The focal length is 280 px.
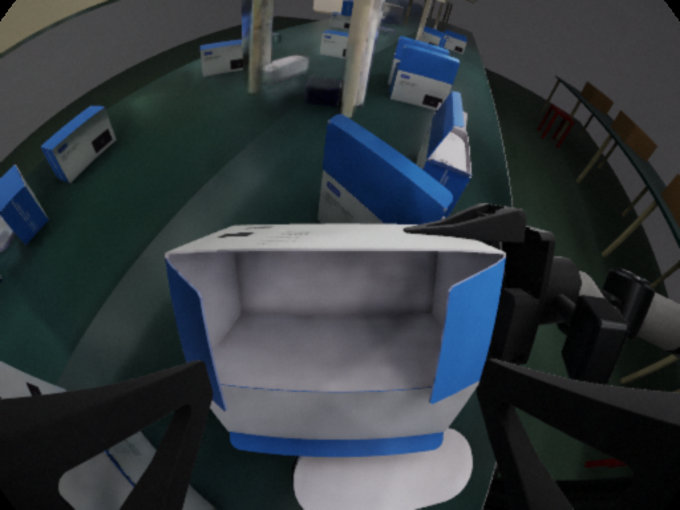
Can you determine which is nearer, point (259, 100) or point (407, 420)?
point (407, 420)

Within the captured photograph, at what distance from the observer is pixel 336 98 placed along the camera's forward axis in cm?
69.6

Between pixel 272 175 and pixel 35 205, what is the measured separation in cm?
53.9

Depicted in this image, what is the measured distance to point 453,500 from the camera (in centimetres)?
24.5

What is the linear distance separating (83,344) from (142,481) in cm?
41.3

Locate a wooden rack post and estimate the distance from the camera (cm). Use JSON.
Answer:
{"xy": [355, 64], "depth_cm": 56.0}

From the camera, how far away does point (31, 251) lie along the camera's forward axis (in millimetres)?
337

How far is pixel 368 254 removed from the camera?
0.24m

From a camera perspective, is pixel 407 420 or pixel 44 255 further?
pixel 44 255

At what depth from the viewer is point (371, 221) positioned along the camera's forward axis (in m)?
0.36

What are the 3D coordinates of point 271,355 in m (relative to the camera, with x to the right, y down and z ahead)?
(-0.047, 0.069, 0.185)

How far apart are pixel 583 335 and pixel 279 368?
180 millimetres

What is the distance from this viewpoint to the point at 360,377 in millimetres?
162

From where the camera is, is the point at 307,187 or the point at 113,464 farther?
the point at 307,187

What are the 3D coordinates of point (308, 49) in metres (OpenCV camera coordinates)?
(-0.144, -0.944, 1.067)

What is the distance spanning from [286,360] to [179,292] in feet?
0.29

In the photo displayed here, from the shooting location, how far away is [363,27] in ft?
1.57

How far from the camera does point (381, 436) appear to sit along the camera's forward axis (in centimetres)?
18.9

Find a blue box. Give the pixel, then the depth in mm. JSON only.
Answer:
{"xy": [23, 206], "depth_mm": 308}
